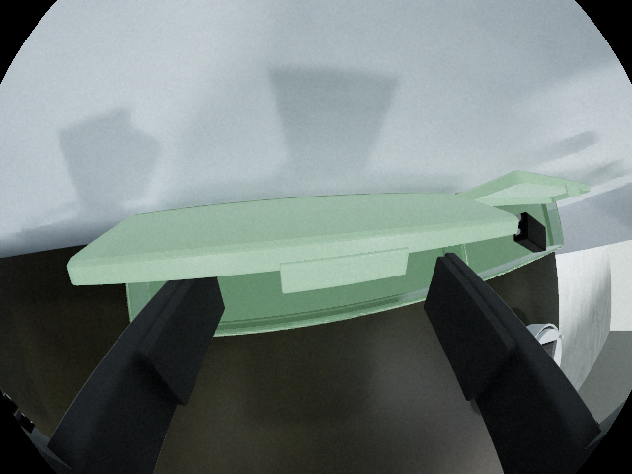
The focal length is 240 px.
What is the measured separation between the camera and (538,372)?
0.027 m

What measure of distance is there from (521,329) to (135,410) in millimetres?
84

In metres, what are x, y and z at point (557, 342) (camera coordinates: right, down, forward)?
(0.221, 0.096, 0.126)

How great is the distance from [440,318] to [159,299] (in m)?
0.080

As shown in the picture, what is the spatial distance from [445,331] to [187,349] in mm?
73

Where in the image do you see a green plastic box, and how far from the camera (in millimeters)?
(319,275), 64 millimeters

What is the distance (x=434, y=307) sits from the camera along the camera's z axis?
71mm

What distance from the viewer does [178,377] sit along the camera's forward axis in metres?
0.044

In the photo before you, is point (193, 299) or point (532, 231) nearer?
point (193, 299)

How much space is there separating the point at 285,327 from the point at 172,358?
6.2 centimetres

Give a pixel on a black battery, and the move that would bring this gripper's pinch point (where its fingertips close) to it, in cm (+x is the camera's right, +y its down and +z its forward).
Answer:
(530,231), offset (18.6, -2.1, 7.7)

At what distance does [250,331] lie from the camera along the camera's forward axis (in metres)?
0.098

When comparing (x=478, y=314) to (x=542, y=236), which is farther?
(x=542, y=236)

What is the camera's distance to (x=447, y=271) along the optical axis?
0.212 ft

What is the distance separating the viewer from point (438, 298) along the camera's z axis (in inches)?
2.72

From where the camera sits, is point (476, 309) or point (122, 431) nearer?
point (122, 431)

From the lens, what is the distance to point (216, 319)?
72 millimetres

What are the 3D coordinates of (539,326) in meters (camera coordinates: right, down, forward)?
(0.189, 0.075, 0.132)

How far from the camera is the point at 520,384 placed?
3.0 centimetres
